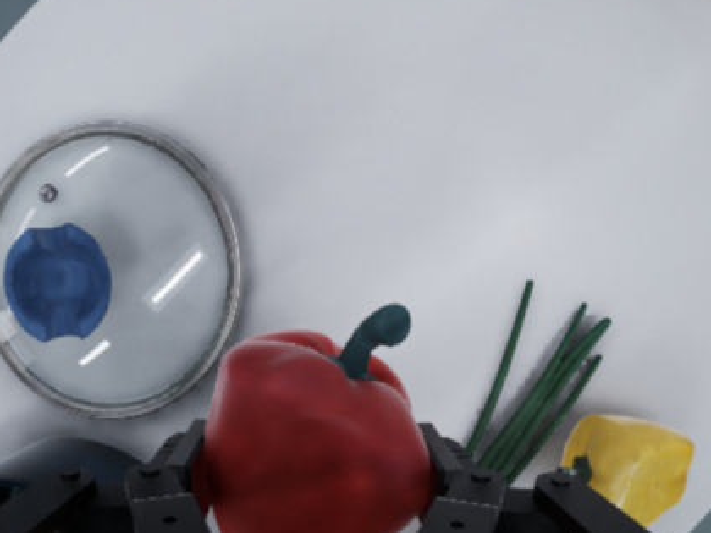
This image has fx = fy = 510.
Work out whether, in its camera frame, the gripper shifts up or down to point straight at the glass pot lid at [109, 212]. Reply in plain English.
Up, in the image.
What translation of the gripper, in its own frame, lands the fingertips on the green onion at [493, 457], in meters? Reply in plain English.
Move 0.10 meters right, 0.06 meters down and 0.11 meters forward.
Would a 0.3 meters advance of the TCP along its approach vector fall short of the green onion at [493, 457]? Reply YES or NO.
NO.
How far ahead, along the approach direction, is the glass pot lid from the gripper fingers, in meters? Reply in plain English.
Something like 0.11 meters.
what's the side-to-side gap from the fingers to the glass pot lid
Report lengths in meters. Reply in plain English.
Estimate: 0.11 meters left.
